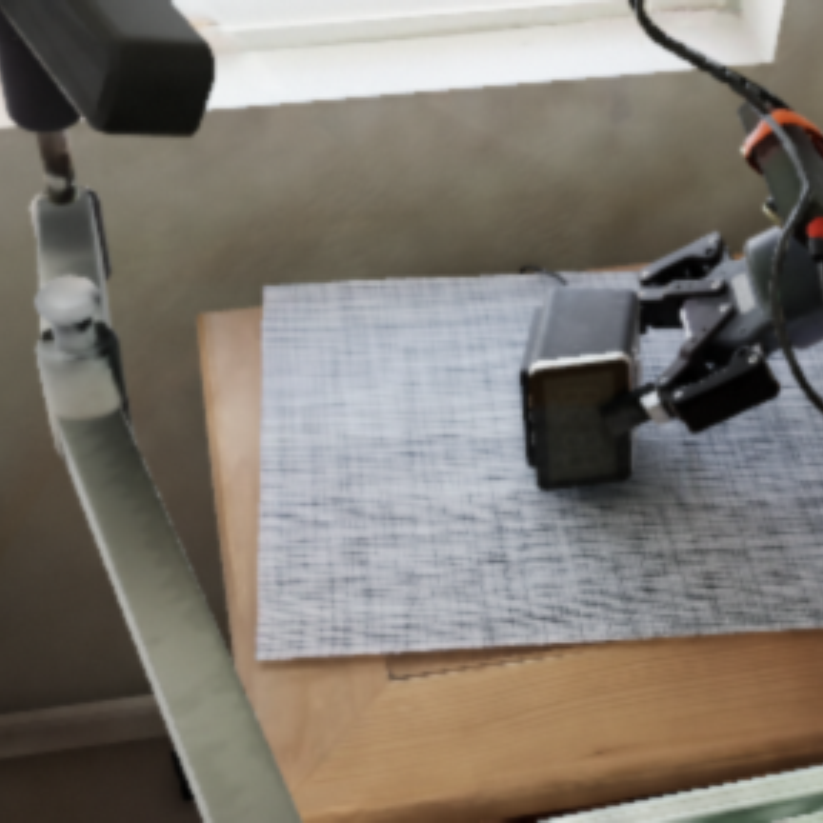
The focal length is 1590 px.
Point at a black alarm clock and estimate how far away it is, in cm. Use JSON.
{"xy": [587, 347], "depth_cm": 94.0}
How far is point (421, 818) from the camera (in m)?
0.851
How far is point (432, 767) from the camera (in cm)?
86.1
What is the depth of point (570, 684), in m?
0.902
